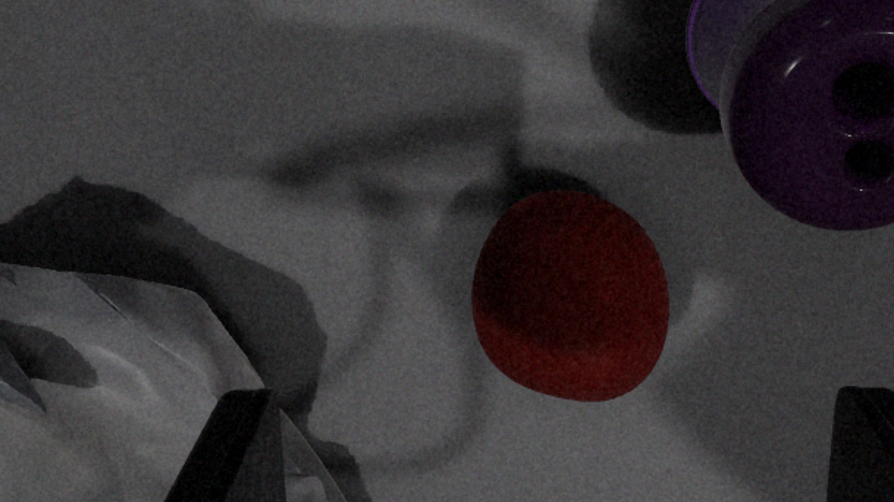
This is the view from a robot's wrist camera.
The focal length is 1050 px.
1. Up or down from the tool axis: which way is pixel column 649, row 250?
You'd move down.
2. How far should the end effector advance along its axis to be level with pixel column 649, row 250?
Approx. 95 millimetres.
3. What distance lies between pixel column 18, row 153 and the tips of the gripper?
172 millimetres in a straight line.
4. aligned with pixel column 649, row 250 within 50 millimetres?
yes
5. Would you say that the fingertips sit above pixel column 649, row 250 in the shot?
No.
